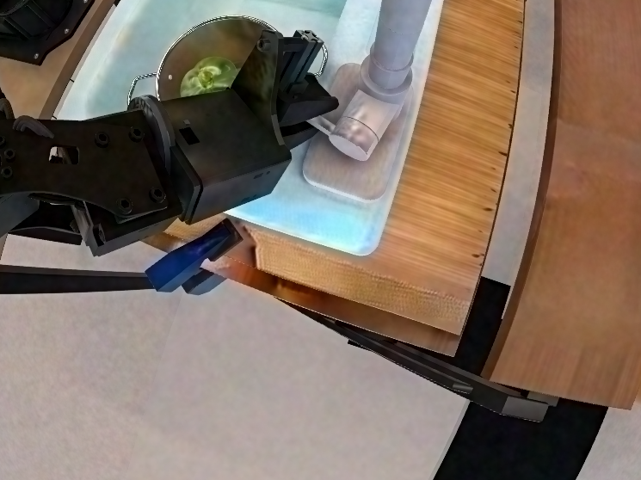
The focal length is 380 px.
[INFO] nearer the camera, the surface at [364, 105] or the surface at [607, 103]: The surface at [364, 105].
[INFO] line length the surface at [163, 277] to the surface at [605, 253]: 32.6 centimeters.
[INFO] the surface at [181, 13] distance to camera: 29.6 centimeters.
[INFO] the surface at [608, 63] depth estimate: 23.9 centimeters.
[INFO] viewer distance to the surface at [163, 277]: 26.3 centimeters.
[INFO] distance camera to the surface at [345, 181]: 22.1 centimeters.
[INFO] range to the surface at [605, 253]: 22.6 centimeters.
